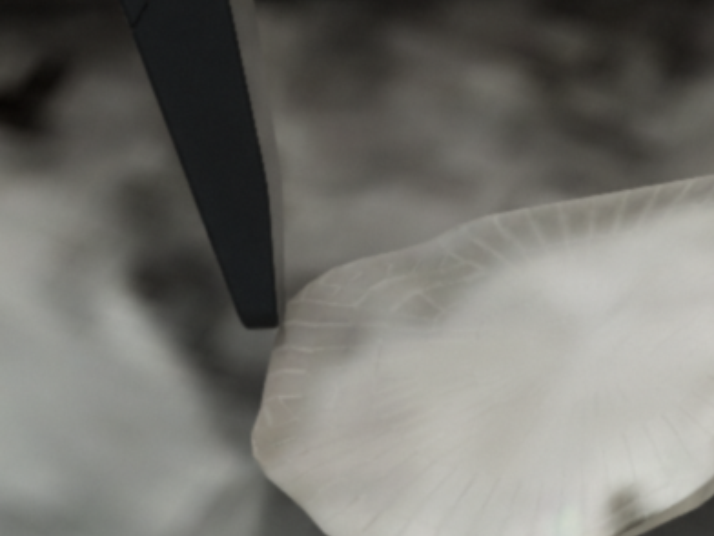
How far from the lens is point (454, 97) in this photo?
0.60m

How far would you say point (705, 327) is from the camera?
1.724ft

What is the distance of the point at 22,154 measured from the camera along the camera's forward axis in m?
0.60

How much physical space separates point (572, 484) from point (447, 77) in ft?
0.31

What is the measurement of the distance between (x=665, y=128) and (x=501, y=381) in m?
0.07

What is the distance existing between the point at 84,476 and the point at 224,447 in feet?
0.05

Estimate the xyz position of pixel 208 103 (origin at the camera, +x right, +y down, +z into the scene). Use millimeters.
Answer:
(-16, -17, 523)

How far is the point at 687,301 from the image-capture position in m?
0.53

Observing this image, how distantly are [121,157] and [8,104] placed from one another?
0.02 m

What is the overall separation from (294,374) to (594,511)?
0.127 ft

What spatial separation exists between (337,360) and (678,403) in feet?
0.13

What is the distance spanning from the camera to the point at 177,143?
525 millimetres

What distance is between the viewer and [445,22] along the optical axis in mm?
605

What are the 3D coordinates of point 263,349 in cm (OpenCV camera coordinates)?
(-1.1, 0.9, 57.5)

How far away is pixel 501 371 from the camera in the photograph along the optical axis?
52.7cm

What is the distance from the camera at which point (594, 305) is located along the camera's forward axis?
0.53 metres

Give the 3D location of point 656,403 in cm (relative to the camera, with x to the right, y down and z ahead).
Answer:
(3.1, 1.4, 51.9)

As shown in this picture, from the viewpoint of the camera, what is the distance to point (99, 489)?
56.0 cm
